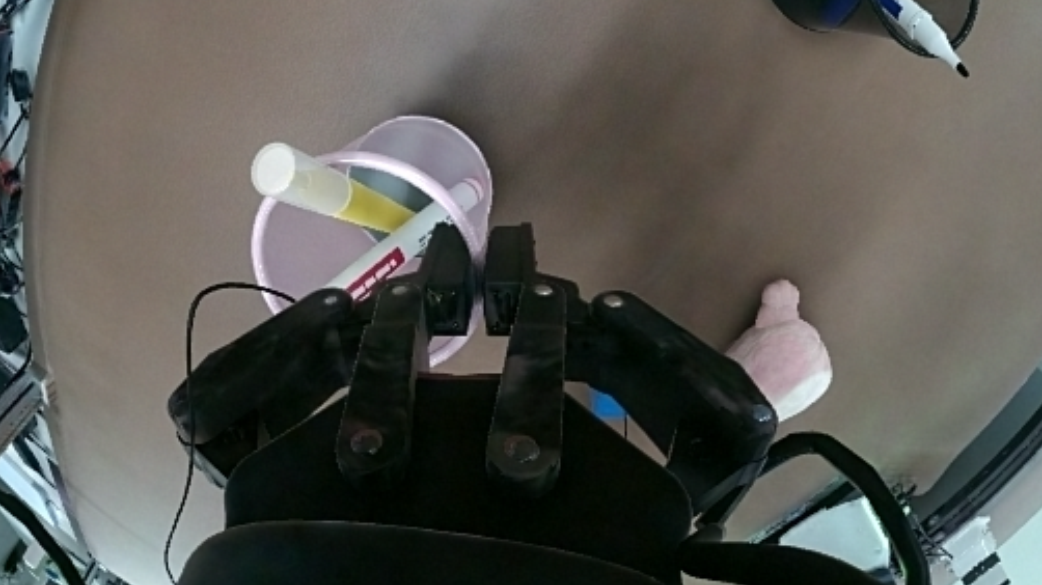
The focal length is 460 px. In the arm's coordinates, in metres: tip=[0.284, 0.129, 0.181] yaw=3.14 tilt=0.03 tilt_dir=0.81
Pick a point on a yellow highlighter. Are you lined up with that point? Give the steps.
Yellow highlighter: pixel (387, 214)
Where the gripper would land: (497, 174)
Offset right in the image ≈ -0.040 m
Offset up in the image ≈ 0.011 m (measured parallel to the ground, though from here the point appears below the landing spot)
Image right, in the arm's axes = (cos(yaw), sin(yaw)) = (cos(3.14), sin(3.14)) = (-1.000, 0.002)
Image up, in the arm's axes = (-sin(yaw), cos(yaw)) = (-0.002, -1.000)
Move = offset right * image right + offset up * image up = -0.040 * (-1.000, 0.002) + 0.011 * (-0.002, -1.000) = (0.040, -0.011) m
Target = tip + move = (0.284, 0.129) + (0.040, -0.011) = (0.324, 0.118) m
Distance to move = sqrt(0.040^2 + (-0.011)^2) = 0.041 m
Lined up (within 0.02 m)? 0.041 >= 0.02, so no
